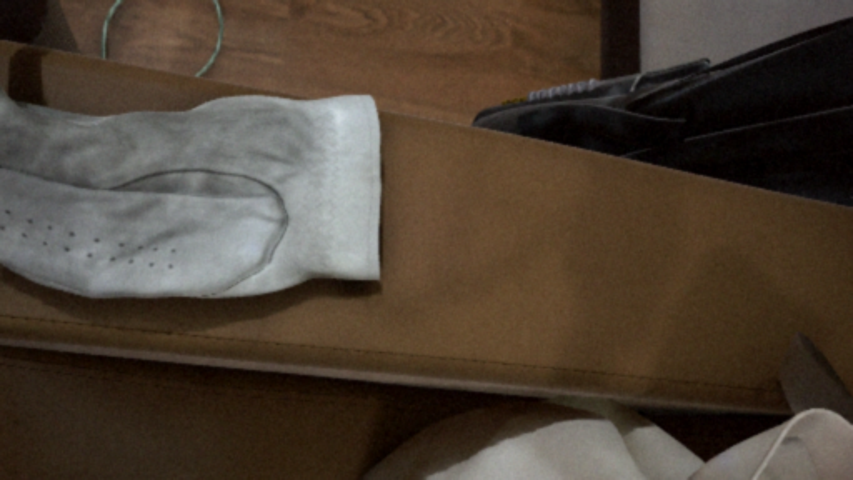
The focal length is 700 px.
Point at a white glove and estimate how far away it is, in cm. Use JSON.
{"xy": [109, 212], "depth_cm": 21.2}
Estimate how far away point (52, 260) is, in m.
0.21
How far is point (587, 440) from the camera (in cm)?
30.4
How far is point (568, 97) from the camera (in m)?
0.76
